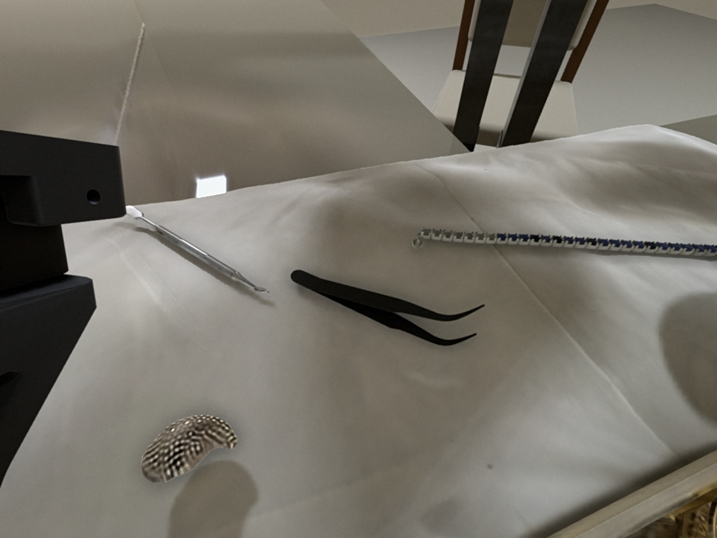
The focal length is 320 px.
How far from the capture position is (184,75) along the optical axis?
45.6cm

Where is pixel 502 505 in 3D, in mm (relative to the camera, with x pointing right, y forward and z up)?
(50, 112, -82)

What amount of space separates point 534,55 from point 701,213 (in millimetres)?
415

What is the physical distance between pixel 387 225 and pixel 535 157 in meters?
0.146

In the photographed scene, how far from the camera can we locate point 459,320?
0.524 ft

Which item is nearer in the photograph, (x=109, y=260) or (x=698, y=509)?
(x=698, y=509)

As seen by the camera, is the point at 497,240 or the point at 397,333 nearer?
the point at 397,333

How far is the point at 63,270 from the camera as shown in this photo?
7.1 centimetres

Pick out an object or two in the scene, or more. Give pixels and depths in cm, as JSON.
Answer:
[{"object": "black curved tweezers", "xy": [376, 304], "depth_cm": 15.3}, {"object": "checkered curved earring", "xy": [191, 448], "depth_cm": 10.9}, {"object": "silver blue jewellery chain", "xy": [685, 251], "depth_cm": 18.0}]

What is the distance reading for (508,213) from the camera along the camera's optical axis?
0.686 feet

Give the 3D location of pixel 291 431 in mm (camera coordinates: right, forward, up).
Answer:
(-27, 129, -65)

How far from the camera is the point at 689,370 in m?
0.144

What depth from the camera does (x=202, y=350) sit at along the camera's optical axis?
0.497ft

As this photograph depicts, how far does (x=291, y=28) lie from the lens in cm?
59.5

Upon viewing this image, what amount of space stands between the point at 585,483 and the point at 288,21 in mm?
788

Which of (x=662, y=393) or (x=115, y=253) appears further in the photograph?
(x=115, y=253)

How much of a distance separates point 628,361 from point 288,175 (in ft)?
0.890

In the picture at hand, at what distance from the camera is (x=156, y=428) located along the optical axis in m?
0.131
